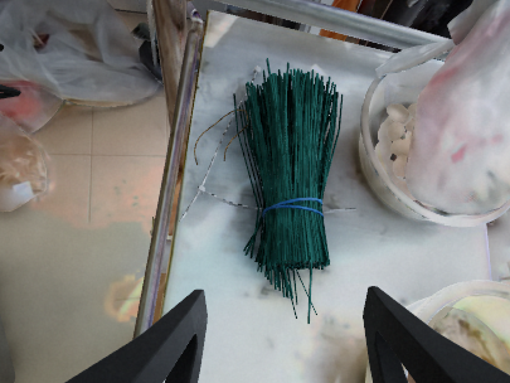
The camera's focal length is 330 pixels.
Relative to the gripper, is the crumpled plastic bag @ <491, 106> on the left? Return a boolean.
False
How far should the hand move laterally to line up with the surface at <398, 87>? Tell me briefly.
0.095 m to the right.
Give me the depth of the crumpled plastic bag @ <491, 106>. Answer in a sentence.
The camera is 0.187 m from the crumpled plastic bag @ <491, 106>.
If you want to line up with the surface at <456, 207>, is it a left or a right move? Tell me briefly.
Confirmed: right.
what is distance of the surface at <153, 281> to the camera
Tell me briefly.
Looks like 0.217 m.
